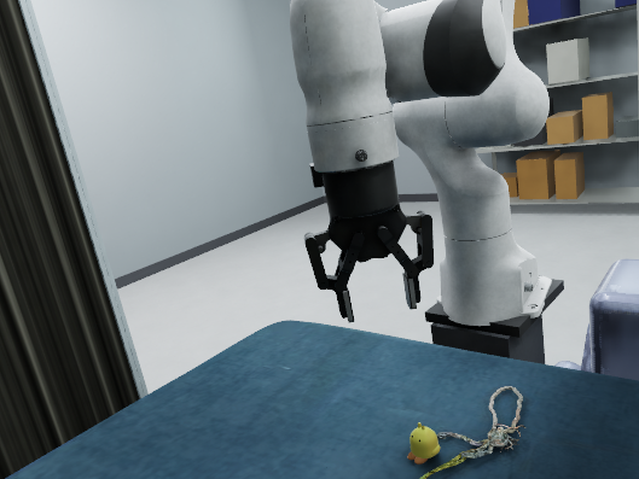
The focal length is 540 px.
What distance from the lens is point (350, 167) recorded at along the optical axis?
509 mm

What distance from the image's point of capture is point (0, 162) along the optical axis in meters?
1.256

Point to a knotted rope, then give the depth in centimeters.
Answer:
(499,442), 57.9 centimeters

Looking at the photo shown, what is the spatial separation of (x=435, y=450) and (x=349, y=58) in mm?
419

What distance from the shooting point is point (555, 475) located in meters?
0.528

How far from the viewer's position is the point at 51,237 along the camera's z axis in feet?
4.425

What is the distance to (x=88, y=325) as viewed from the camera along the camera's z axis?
142.8 centimetres

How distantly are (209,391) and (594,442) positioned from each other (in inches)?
21.18

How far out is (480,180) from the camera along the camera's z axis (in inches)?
31.92

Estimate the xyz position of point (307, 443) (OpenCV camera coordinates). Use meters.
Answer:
(-0.014, 0.251, 0.660)

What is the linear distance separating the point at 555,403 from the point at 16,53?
4.378ft

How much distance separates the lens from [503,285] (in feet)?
2.740

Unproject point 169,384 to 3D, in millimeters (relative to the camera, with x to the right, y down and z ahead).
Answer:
(-240, 234, 880)

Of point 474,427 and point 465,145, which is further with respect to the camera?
point 465,145

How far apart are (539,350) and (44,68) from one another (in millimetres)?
1272

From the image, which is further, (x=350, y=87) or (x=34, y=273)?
(x=34, y=273)

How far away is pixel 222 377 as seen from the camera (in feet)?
2.852

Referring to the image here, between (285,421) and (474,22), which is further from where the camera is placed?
(285,421)

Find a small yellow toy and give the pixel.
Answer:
[422,440]
